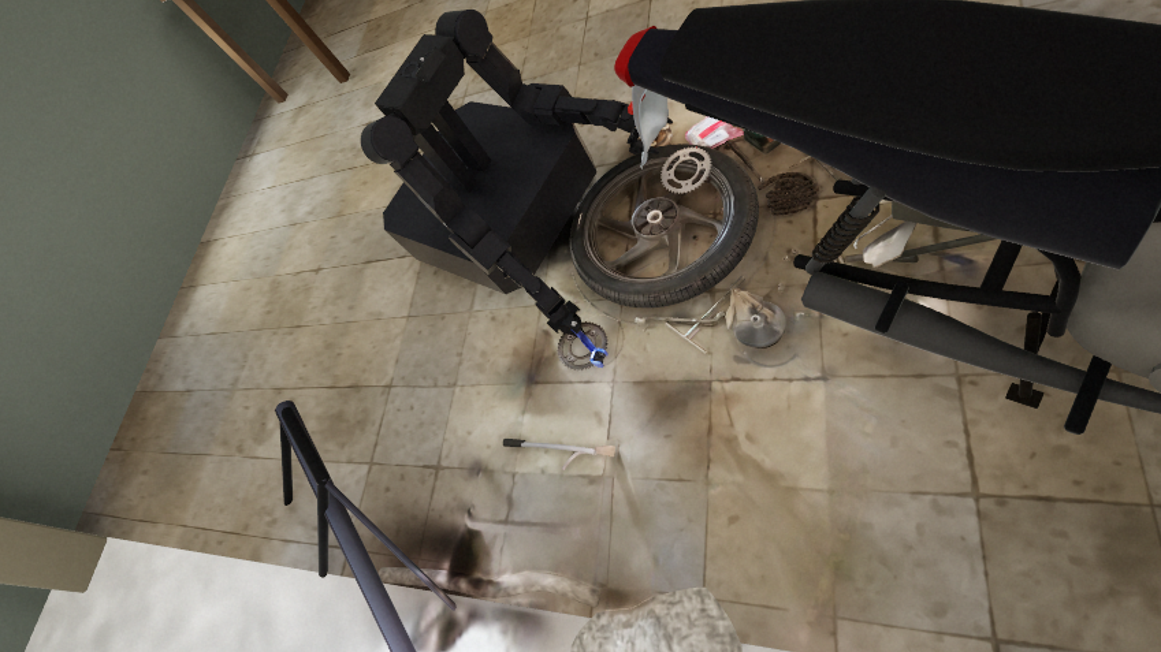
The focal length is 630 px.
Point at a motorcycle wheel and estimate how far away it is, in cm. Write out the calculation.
Location: (683, 284)
Opposite edges: (575, 270), (751, 182)
Span in pixels = √((751 − 575)² + (270 − 182)²) = 197 px
True span ≈ 59.1 cm
Depth = focal length × true span / span in pixels = 630 × 59.1 / 197 = 189.0 cm
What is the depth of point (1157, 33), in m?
0.846
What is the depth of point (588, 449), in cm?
180.6
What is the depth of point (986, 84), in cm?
91.0
